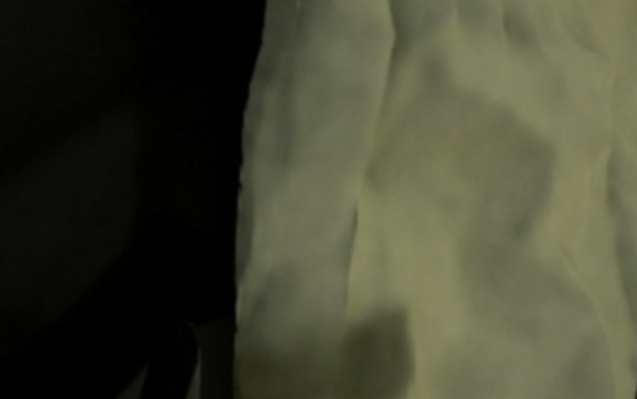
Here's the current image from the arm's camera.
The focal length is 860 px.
[INFO] viewer distance to the spot at 59,258: 16.8 centimeters
[INFO] distance from the spot at 301,110 to the spot at 603,70: 8.2 centimeters
[INFO] more remote of the spot at 424,53 and the spot at 603,70: The spot at 603,70
